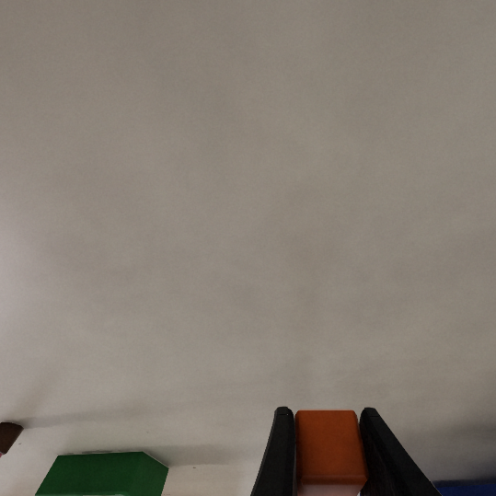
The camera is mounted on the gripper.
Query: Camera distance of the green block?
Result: 22.6cm, roughly.
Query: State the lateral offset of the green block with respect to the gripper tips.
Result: 16.3cm to the left to line up with the green block.
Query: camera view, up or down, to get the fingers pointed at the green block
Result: Go down.
